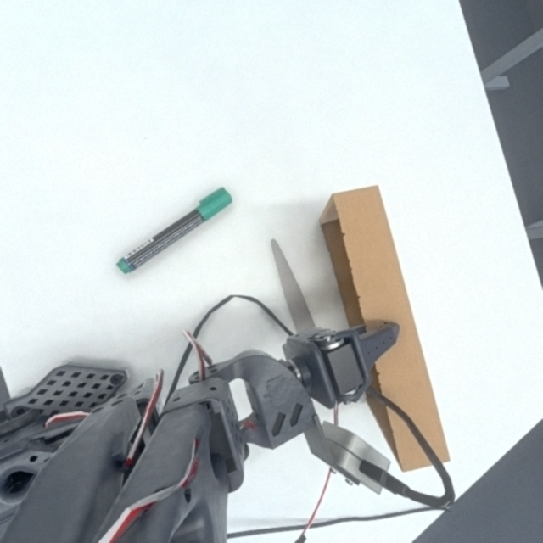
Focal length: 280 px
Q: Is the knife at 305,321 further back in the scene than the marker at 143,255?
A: Yes
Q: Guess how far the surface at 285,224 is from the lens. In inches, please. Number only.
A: 13.7
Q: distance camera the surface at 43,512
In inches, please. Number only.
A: 3.5
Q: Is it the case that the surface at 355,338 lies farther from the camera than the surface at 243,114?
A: No
